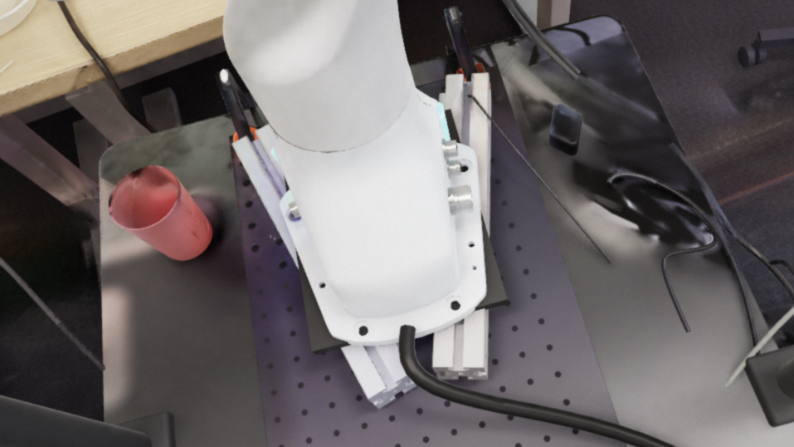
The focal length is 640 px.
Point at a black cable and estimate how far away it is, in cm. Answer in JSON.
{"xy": [88, 45], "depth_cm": 71.5}
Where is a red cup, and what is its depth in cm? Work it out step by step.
Position in the image: (158, 211)
Edge pixels: (145, 242), (181, 183)
Size in the image = √((181 − 145)² + (242 − 183)²) = 69 px
Actual size ≈ 6.7 cm
Depth = focal length × actual size ÷ size in the image = 640 × 6.7 ÷ 69 = 62.1 cm
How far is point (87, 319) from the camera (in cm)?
151.5
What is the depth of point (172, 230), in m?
0.597
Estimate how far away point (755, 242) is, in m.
1.431
